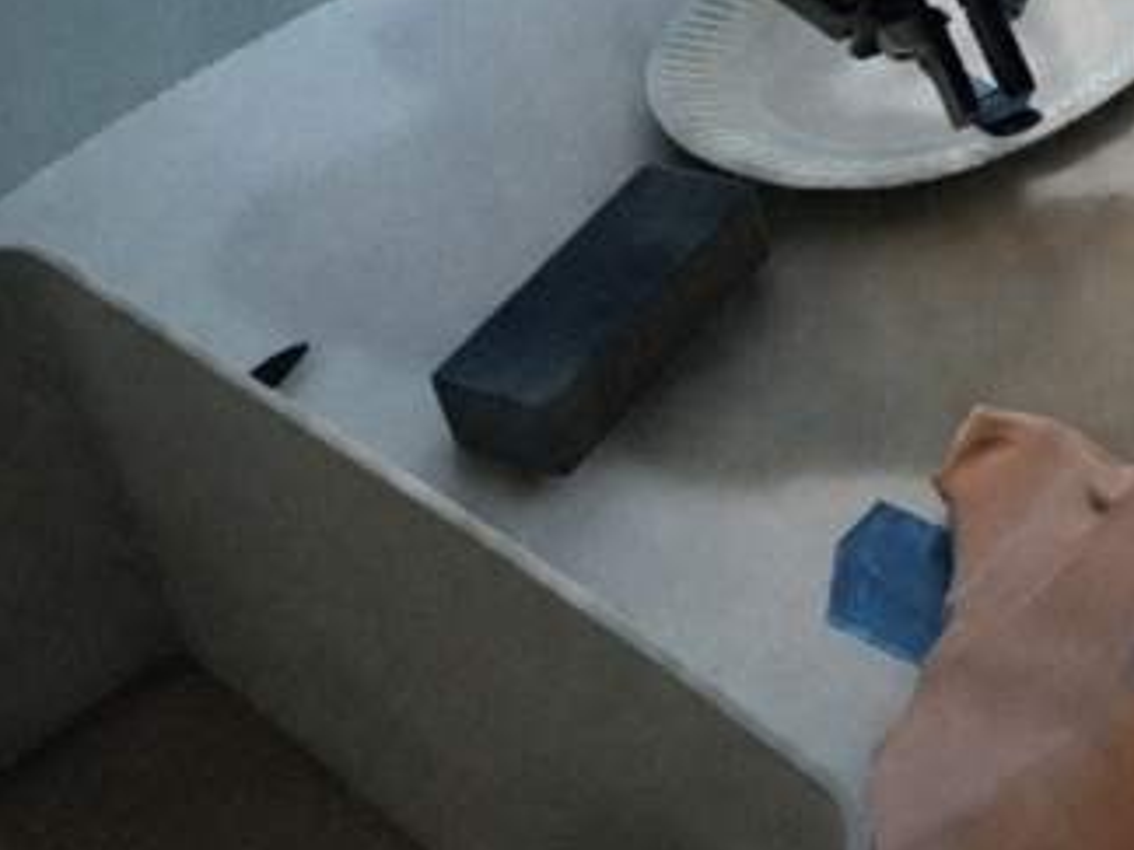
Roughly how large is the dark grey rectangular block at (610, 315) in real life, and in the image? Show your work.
Physical size ≈ 13.3 cm
Edges: (472, 454), (744, 182)
Size in pixels = √((744 − 472)² + (454 − 182)²) = 385 px
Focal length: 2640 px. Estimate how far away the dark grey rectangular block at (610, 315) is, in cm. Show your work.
Distance from the camera = focal length × physical size ÷ size in pixels = 2640 × 13.3 ÷ 385 = 91.2 cm
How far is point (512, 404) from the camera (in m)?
0.84
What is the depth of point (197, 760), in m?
0.77
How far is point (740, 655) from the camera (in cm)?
77.3
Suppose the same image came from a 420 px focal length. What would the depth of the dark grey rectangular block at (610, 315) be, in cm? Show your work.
Distance from the camera = focal length × physical size ÷ size in pixels = 420 × 13.3 ÷ 385 = 14.5 cm
